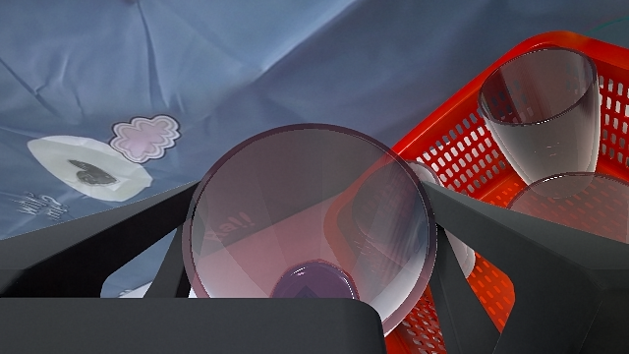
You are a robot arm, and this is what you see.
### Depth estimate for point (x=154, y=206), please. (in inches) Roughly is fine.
around 4 inches

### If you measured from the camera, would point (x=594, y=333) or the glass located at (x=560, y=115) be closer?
point (x=594, y=333)

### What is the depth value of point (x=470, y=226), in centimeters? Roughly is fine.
around 9 centimeters

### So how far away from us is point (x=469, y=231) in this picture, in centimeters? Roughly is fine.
around 9 centimeters

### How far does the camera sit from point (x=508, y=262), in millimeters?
around 71 millimeters

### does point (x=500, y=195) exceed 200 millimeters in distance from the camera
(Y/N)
Y

